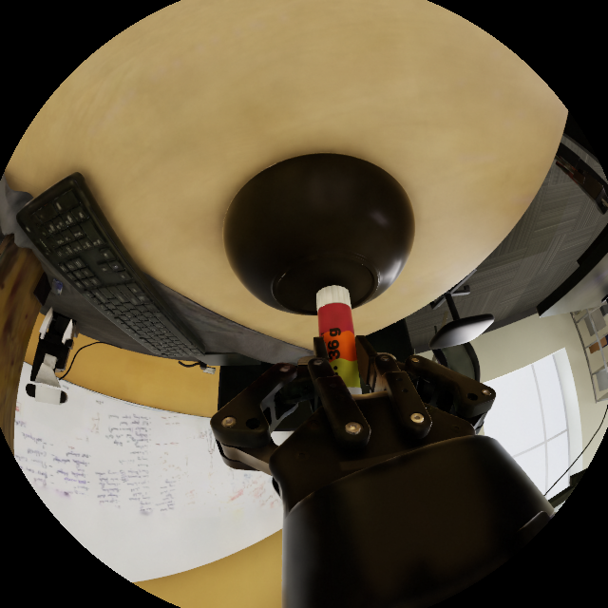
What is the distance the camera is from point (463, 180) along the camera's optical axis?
15.2 cm

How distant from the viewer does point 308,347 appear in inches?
19.59

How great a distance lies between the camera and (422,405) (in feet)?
0.248

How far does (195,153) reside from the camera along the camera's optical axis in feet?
0.435

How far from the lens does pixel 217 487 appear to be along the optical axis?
1172 mm

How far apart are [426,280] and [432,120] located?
0.740 feet

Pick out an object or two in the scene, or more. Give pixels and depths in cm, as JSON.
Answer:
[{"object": "bowl", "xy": [358, 228], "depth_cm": 15.0}, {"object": "black keyboard", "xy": [99, 265], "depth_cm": 18.7}]

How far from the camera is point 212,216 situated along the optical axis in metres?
0.189

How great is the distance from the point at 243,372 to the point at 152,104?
613 millimetres

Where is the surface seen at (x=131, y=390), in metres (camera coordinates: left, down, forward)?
(0.987, 0.497, 0.962)

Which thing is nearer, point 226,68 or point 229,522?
point 226,68

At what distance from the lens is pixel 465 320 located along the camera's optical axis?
44.69 inches

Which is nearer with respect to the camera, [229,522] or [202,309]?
[202,309]

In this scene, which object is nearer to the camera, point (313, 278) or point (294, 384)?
point (294, 384)

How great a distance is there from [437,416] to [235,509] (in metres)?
2.010

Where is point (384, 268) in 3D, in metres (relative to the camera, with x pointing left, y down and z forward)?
(-0.068, -0.030, 0.182)

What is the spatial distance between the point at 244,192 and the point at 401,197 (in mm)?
126

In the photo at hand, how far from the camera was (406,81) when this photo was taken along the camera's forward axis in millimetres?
87
